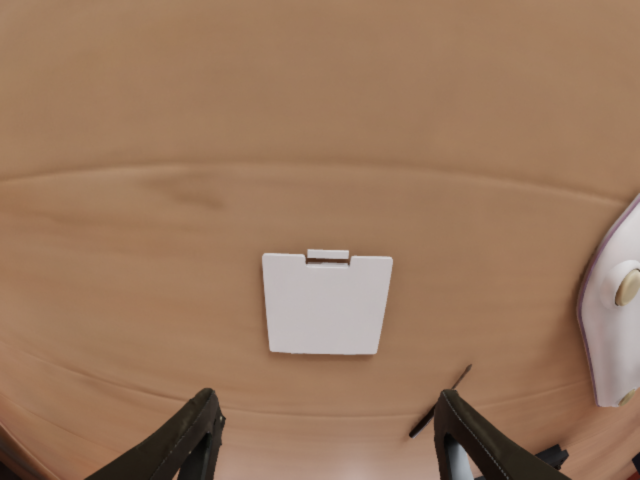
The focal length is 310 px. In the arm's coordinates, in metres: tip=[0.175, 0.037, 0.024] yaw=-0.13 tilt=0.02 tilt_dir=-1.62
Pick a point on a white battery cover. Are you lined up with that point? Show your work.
White battery cover: pixel (335, 293)
Spot straight below the gripper: (327, 300)
Offset right in the image ~ 0.003 m
Offset up in the image ~ 0.004 m
Image right, in the arm's axes = (cos(yaw), sin(yaw)) = (cos(-0.13), sin(-0.13)) = (0.992, -0.130)
Image up, in the arm's axes = (-sin(yaw), cos(yaw)) = (0.130, 0.992)
Move = offset right * image right + offset up * image up = 0.003 * (0.992, -0.130) + 0.004 * (0.130, 0.992) = (0.003, 0.004) m
Goal = tip + move = (0.175, 0.037) + (0.003, 0.004) = (0.178, 0.041) m
Distance to move = sqrt(0.003**2 + 0.004**2) = 0.005 m
Lined up (within 0.02 m)? 0.005 < 0.02, so yes
